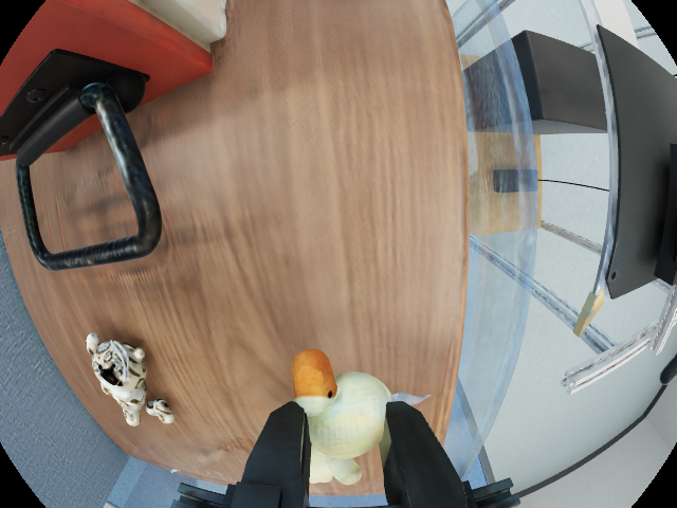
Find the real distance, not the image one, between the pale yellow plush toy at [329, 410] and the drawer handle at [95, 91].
12.6 cm

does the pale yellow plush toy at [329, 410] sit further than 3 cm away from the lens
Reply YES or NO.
YES

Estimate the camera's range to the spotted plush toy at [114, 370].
10.6 cm

